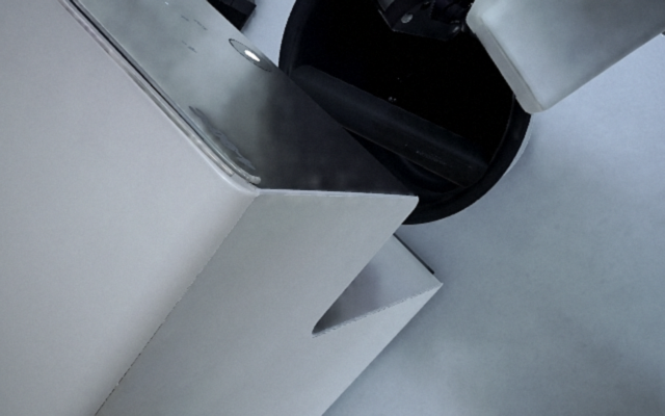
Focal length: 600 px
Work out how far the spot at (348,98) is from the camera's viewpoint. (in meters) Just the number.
0.388
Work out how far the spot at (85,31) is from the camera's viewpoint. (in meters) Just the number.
0.153
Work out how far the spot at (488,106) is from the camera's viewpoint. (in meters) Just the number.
0.484
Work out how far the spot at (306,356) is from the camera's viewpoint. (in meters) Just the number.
0.305
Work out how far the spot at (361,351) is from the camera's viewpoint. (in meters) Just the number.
0.425
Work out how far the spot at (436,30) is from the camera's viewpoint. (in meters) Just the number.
0.292
